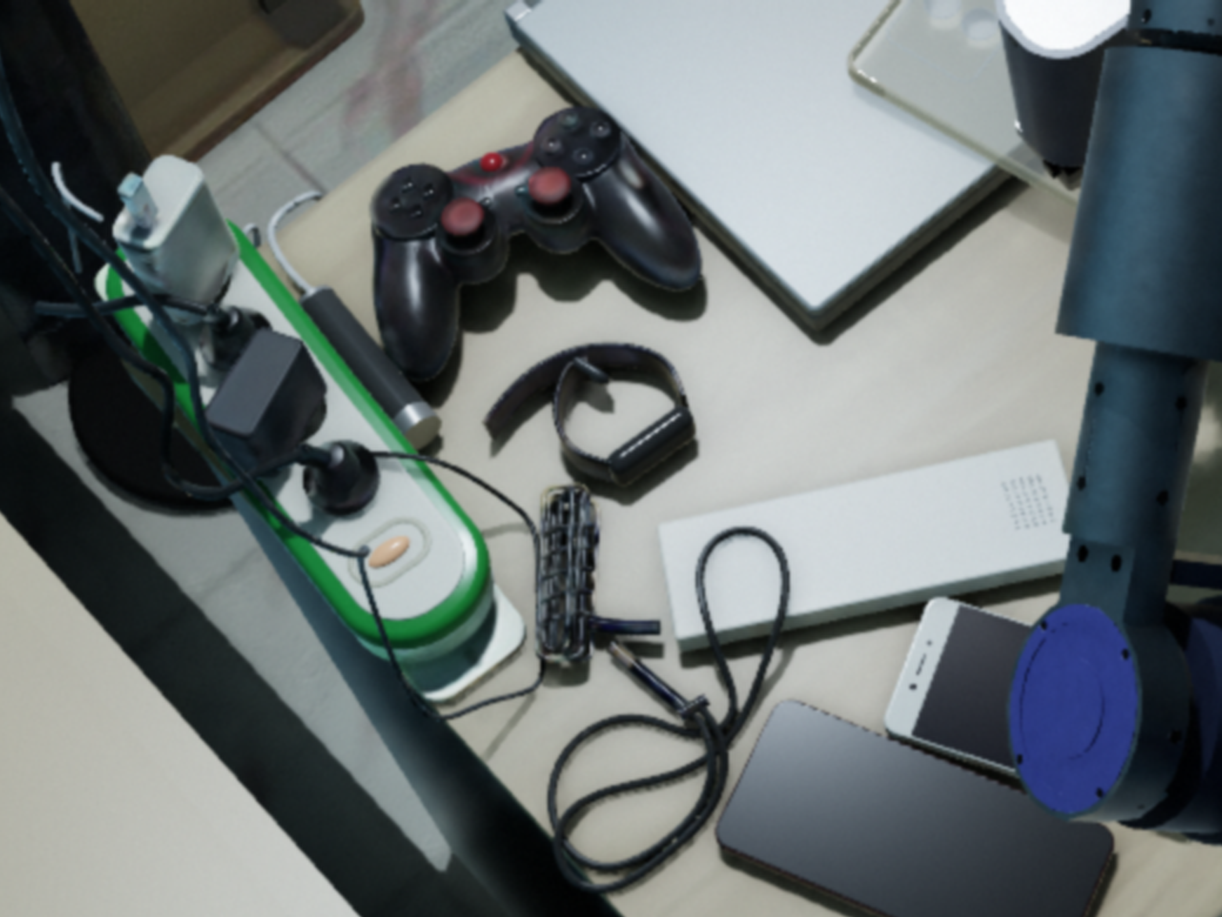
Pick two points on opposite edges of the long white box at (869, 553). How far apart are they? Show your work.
True size: about 6.1 cm
Edge pixels: (855, 482), (882, 611)
Size in pixels = sqrt((882 - 855)^2 + (611 - 482)^2) = 132 px
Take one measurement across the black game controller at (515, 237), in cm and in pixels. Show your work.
True size: about 14.7 cm
Edge pixels: (371, 288), (664, 185)
Size in pixels = sqrt((664 - 371)^2 + (288 - 185)^2) = 311 px
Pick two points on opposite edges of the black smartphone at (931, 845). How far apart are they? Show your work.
True size: about 16.0 cm
Edge pixels: (745, 767), (1087, 912)
Size in pixels = sqrt((1087 - 745)^2 + (912 - 767)^2) = 371 px
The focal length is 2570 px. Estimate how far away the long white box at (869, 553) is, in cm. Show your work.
Distance from the camera = focal length * true size / size in pixels = 2570 * 6.1 / 132 = 118.8 cm
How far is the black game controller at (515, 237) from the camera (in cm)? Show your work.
Distance from the camera = focal length * true size / size in pixels = 2570 * 14.7 / 311 = 121.5 cm
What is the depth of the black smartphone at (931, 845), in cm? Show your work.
Distance from the camera = focal length * true size / size in pixels = 2570 * 16.0 / 371 = 110.8 cm
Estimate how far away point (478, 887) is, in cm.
190.3
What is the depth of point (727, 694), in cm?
114.3
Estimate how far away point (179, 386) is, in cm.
119.4
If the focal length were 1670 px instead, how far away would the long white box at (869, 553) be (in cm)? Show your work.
Distance from the camera = focal length * true size / size in pixels = 1670 * 6.1 / 132 = 77.2 cm
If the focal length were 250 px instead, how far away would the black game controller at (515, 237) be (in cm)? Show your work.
Distance from the camera = focal length * true size / size in pixels = 250 * 14.7 / 311 = 11.8 cm
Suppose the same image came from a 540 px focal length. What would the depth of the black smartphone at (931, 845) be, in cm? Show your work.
Distance from the camera = focal length * true size / size in pixels = 540 * 16.0 / 371 = 23.3 cm
